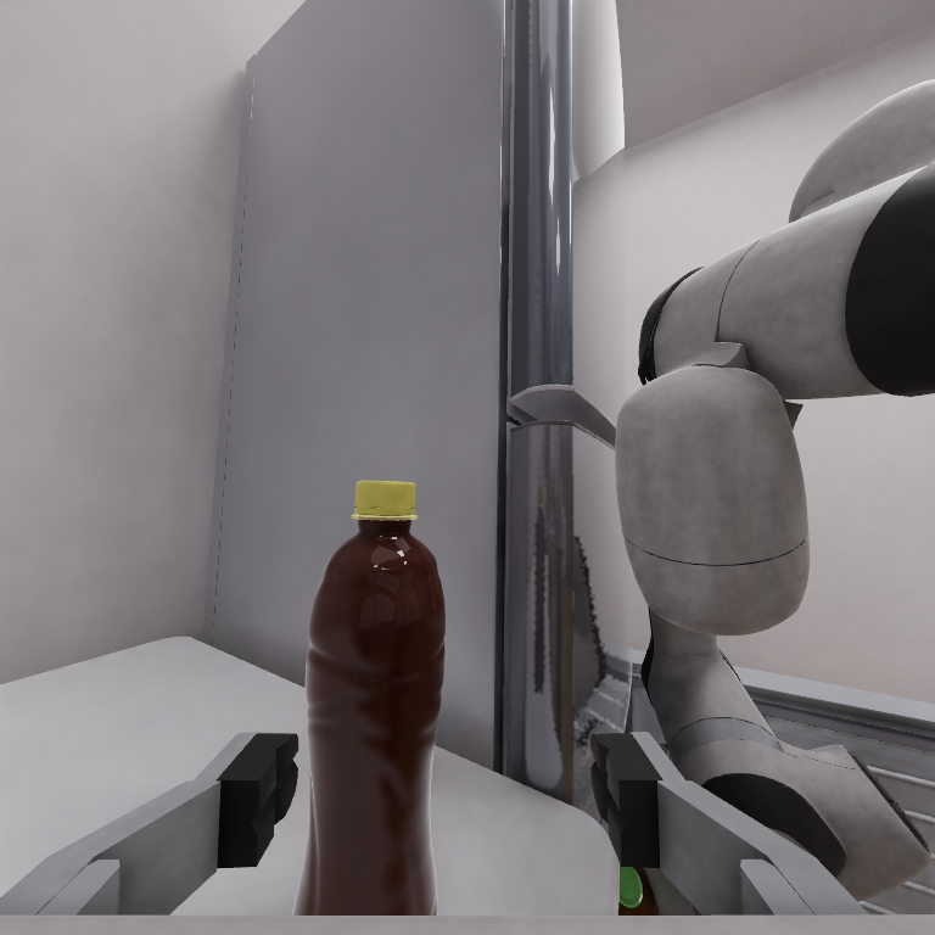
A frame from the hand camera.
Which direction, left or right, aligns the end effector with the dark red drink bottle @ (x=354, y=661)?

left

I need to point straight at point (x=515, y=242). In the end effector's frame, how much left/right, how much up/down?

51 millimeters right; 302 millimeters up

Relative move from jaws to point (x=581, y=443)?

104 millimeters right; 110 millimeters up; 195 millimeters forward

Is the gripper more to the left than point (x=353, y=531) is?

no

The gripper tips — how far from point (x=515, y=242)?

371 millimeters

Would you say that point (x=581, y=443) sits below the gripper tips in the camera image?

no

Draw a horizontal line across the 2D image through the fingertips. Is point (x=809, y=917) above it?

no

